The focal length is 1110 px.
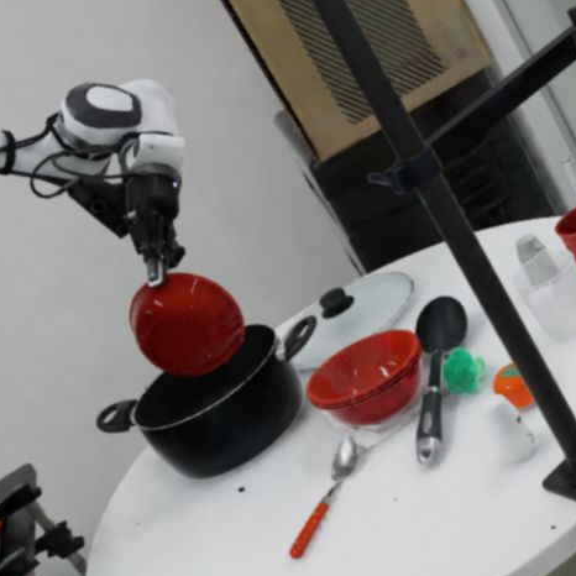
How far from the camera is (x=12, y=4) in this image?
97.01 inches

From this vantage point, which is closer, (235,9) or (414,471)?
(414,471)

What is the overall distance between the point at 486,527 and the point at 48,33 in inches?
68.61

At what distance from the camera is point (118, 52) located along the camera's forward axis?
2.521 metres

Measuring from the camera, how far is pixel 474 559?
3.675 feet

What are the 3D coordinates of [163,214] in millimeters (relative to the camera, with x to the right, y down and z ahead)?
(-177, -104, 1565)

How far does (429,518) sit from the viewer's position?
121.8 centimetres

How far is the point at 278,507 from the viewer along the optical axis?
1.406 metres

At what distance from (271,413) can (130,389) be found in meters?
1.307

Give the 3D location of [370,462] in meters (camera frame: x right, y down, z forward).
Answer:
(0.101, 0.216, 1.381)

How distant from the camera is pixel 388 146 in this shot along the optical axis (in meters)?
1.969

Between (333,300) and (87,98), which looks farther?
(333,300)

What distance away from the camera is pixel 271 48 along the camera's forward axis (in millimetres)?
1812

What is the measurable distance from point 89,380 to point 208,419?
132.0 cm

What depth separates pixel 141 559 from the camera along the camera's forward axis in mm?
1479

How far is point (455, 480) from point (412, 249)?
833 mm

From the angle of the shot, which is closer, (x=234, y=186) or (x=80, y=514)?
(x=234, y=186)
